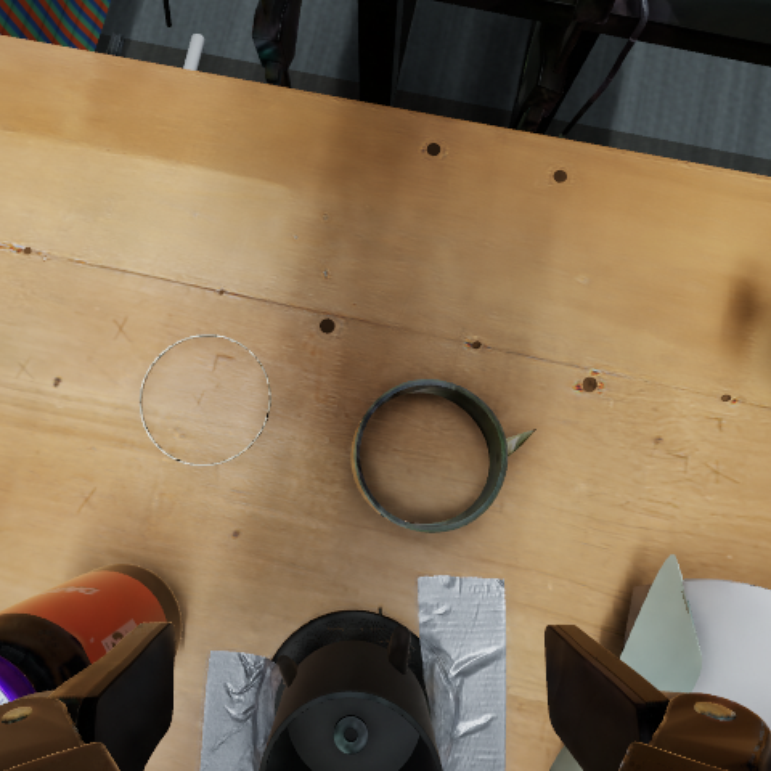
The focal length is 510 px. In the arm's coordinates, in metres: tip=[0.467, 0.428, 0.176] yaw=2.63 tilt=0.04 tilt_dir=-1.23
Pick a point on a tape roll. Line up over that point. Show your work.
Tape roll: pixel (485, 423)
Going straight down, the gripper lands at: (362, 537)
Offset right in the picture ≈ 0.069 m
Offset up in the picture ≈ 0.065 m
Picture right, in the arm's axes = (cos(yaw), sin(yaw)) = (cos(2.63), sin(2.63)) = (-0.872, 0.490)
Picture up, in the arm's axes = (-sin(yaw), cos(yaw)) = (-0.490, -0.872)
Move = offset right · picture right + offset up · picture up = 0.069 · (-0.872, 0.490) + 0.065 · (-0.490, -0.872) = (-0.092, -0.023) m
Target = tip + move = (0.467, 0.428) + (-0.092, -0.023) = (0.375, 0.405) m
Length of the move = √((-0.092)² + (-0.023)²) = 0.095 m
Already lined up (within 0.02 m)? 0.095 ≥ 0.02, so no
